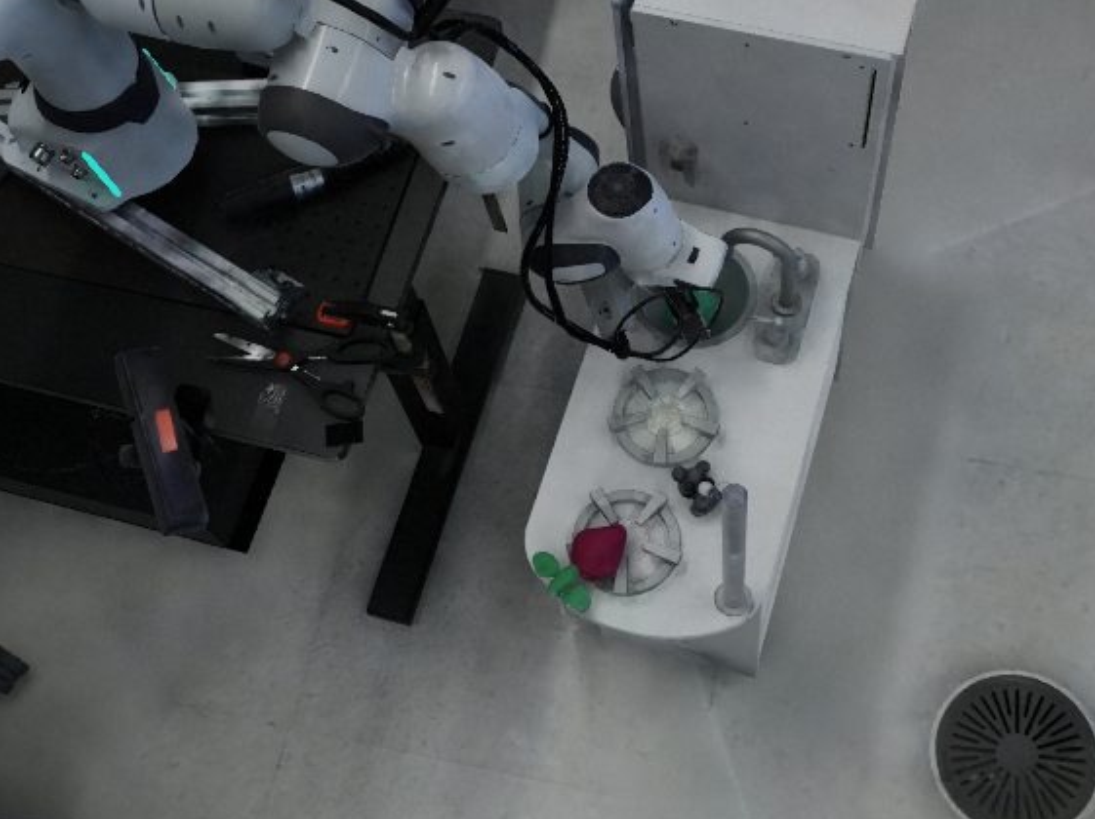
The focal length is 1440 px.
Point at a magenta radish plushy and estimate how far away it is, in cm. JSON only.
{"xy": [586, 558], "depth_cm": 167.6}
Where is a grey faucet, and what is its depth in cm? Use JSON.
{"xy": [773, 242], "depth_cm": 171.4}
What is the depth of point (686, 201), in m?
1.932
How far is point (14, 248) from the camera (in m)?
1.663
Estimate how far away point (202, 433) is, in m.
1.553
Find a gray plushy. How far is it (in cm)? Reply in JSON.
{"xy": [701, 494], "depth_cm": 172.0}
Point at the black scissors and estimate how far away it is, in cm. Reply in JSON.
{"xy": [254, 359], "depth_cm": 157.9}
